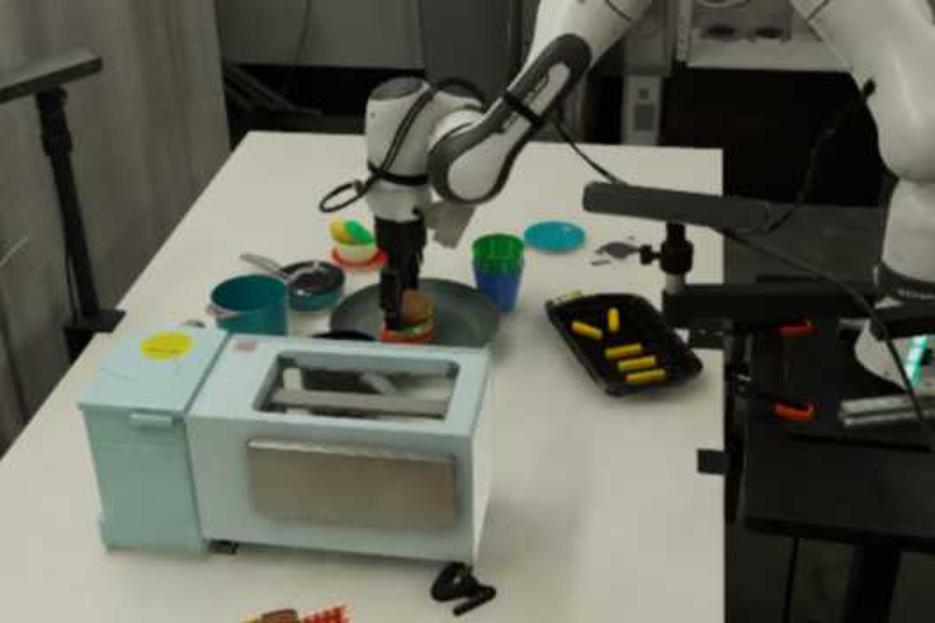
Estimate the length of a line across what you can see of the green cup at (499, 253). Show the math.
True size ≈ 7.5 cm
Edges: (473, 253), (523, 253)
Apparent size = 523 − 473 = 50 px
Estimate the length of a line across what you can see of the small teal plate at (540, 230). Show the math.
True size ≈ 9.8 cm
Edges: (524, 235), (583, 235)
Apparent size = 583 − 524 = 59 px
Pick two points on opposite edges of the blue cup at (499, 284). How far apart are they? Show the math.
True size ≈ 6.5 cm
Edges: (476, 286), (520, 284)
Apparent size = √((520 − 476)² + (286 − 284)²) = 44 px
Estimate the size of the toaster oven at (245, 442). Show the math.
True size ≈ 46.0 cm
Edges: (85, 429), (493, 464)
Apparent size = √((493 − 85)² + (464 − 429)²) = 409 px
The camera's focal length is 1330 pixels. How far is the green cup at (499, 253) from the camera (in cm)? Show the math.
Depth = focal length × true size / apparent size = 1330 × 7.5 / 50 = 199.5 cm
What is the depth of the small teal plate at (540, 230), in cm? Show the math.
Depth = focal length × true size / apparent size = 1330 × 9.8 / 59 = 220.9 cm
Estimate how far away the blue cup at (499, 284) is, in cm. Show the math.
Depth = focal length × true size / apparent size = 1330 × 6.5 / 44 = 196.5 cm
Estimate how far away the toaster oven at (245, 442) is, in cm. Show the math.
Depth = focal length × true size / apparent size = 1330 × 46.0 / 409 = 149.6 cm
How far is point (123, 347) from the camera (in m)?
1.564
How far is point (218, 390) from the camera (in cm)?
148.3
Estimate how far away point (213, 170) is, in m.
3.490
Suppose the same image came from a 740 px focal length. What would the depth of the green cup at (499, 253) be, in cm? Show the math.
Depth = focal length × true size / apparent size = 740 × 7.5 / 50 = 111.0 cm
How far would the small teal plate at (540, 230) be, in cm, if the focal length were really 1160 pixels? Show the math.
Depth = focal length × true size / apparent size = 1160 × 9.8 / 59 = 192.7 cm
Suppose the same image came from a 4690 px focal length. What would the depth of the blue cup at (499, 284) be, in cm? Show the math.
Depth = focal length × true size / apparent size = 4690 × 6.5 / 44 = 692.8 cm
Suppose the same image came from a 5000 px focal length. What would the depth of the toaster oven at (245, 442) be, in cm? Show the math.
Depth = focal length × true size / apparent size = 5000 × 46.0 / 409 = 562.3 cm
